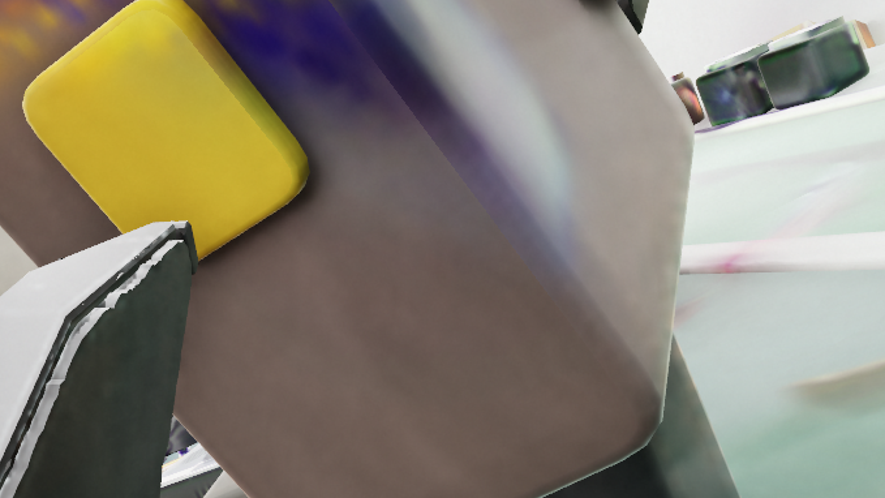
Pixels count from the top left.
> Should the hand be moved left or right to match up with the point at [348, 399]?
left
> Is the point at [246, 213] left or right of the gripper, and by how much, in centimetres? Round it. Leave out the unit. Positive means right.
-4
